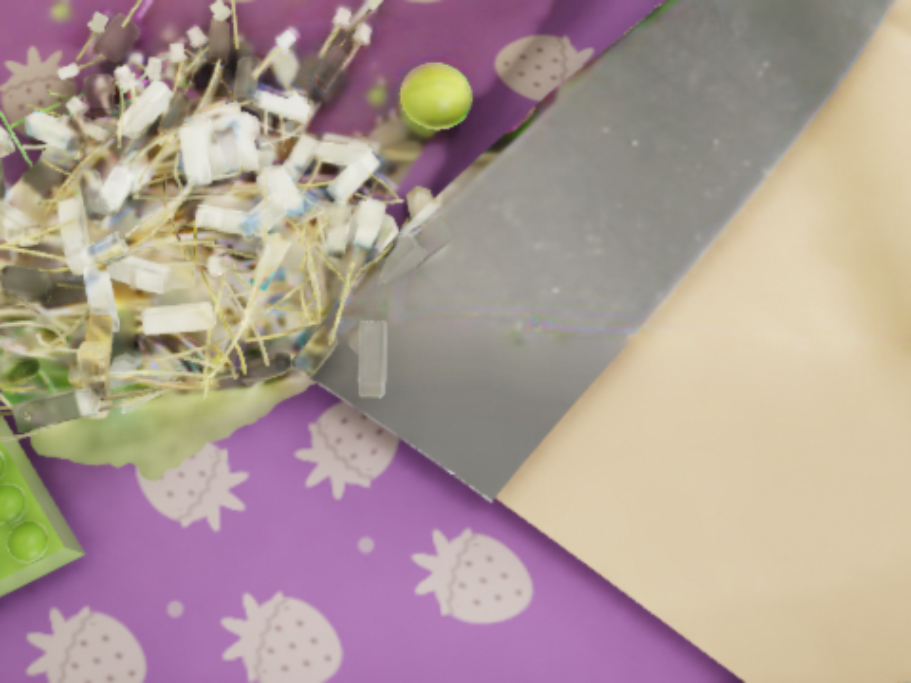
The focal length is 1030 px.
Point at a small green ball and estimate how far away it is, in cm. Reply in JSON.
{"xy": [431, 86], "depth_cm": 43.7}
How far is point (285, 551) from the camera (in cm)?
41.7
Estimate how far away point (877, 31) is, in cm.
46.2
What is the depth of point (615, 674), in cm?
40.4
